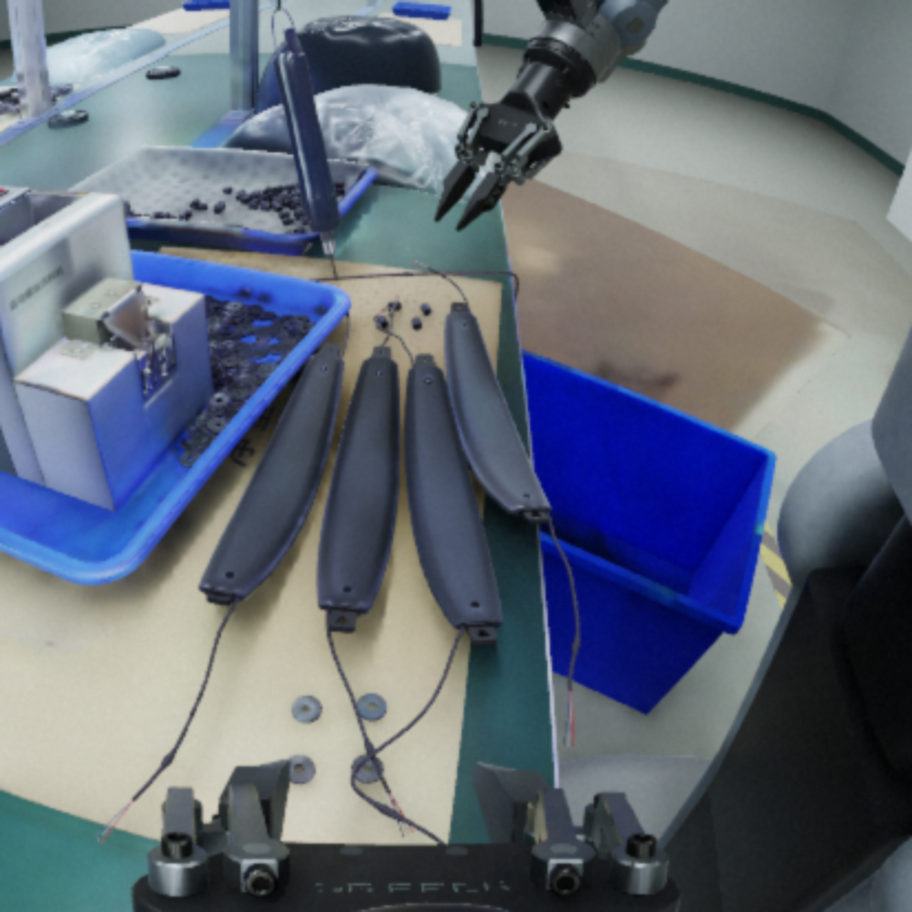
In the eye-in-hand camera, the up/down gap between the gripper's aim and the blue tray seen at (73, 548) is 7.2 cm up.
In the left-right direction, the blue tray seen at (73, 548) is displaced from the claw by 17.4 cm left.
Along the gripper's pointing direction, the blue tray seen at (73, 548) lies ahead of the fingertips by 18.7 cm.
